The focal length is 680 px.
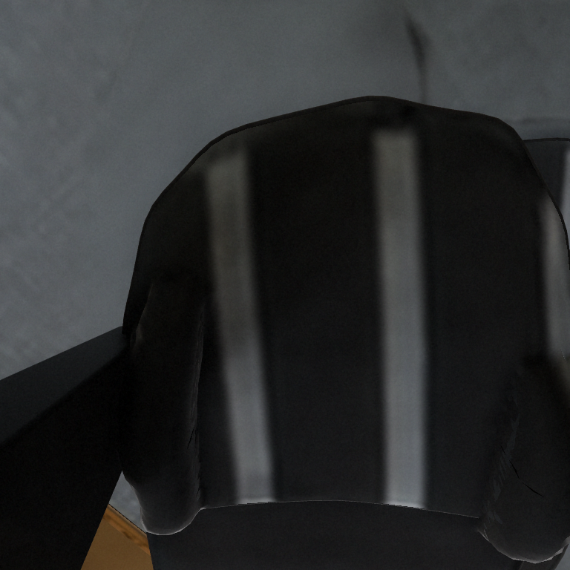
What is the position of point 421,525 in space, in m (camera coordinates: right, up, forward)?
(0.023, -0.041, 0.116)

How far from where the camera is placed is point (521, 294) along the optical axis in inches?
3.78

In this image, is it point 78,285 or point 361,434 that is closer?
point 361,434

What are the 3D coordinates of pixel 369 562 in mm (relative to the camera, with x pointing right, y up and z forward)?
(15, -49, 120)

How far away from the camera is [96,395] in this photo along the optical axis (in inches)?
3.35

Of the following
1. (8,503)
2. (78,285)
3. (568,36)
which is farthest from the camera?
(78,285)

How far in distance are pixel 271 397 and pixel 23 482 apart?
43 mm

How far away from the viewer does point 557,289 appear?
9.6 centimetres

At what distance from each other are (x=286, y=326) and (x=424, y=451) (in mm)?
31

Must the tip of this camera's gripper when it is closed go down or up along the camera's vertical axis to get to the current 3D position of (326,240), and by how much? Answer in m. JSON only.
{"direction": "up", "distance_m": 0.021}

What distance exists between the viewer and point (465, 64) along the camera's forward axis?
5.91 inches

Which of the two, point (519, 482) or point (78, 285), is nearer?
point (519, 482)

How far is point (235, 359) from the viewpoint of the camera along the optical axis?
10.0cm

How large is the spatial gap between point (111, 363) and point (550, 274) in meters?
0.062

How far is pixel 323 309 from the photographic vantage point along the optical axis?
0.321 ft

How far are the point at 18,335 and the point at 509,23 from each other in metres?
0.143

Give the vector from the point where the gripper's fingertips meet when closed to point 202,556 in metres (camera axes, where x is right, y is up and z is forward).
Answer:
(-0.023, -0.034, 0.011)

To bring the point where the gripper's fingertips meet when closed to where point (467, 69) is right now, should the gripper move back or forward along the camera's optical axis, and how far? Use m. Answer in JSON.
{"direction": "forward", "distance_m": 0.041}

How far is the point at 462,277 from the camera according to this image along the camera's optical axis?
0.095 metres

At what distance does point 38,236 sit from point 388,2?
3.93 inches

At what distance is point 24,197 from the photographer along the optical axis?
16.5 cm

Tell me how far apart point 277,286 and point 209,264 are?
1.0 centimetres

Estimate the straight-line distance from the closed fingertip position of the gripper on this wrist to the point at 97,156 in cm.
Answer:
8.6

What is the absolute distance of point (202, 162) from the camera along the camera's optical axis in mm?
92

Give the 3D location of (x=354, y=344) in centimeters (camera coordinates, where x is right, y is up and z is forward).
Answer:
(1.0, -0.9, 10.0)

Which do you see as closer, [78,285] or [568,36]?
[568,36]

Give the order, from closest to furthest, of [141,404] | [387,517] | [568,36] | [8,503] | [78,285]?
[8,503]
[141,404]
[387,517]
[568,36]
[78,285]
